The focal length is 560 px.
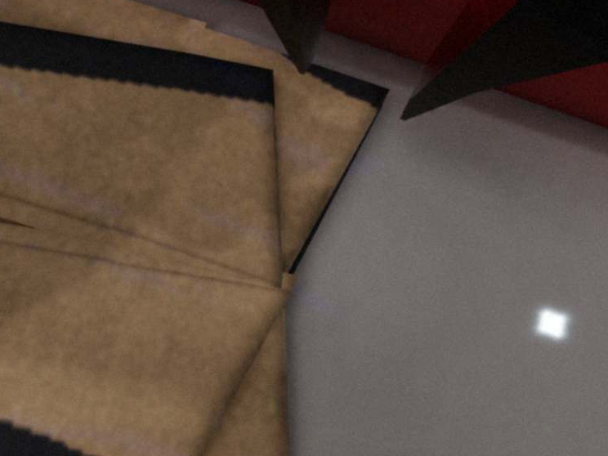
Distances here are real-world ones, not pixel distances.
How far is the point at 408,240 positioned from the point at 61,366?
0.115 metres

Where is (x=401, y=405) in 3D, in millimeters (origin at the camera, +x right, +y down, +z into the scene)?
(31, 56, 178)

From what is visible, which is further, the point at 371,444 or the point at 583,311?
the point at 583,311

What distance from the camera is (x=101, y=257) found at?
0.160 m

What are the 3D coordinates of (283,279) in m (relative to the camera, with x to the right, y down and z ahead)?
(-0.006, 0.016, 0.169)

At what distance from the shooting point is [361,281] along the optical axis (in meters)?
0.187

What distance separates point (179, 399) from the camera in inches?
6.02

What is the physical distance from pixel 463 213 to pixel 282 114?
0.073 meters

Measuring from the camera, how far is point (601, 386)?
19.3 centimetres

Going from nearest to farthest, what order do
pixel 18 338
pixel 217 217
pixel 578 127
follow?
pixel 18 338 → pixel 217 217 → pixel 578 127

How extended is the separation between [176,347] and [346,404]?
56 mm

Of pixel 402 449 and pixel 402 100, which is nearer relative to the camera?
pixel 402 449

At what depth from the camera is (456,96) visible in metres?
0.140

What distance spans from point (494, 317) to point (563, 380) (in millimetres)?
31

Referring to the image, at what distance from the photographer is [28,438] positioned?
0.143 meters

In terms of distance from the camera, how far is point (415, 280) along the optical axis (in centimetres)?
19.1

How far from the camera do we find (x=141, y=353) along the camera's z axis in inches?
6.09

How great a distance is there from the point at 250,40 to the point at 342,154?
0.188 feet

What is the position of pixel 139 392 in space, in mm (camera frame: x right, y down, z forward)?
(-45, 45, 152)

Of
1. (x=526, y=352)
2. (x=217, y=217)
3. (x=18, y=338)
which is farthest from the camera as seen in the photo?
(x=526, y=352)

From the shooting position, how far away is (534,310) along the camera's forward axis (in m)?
0.196
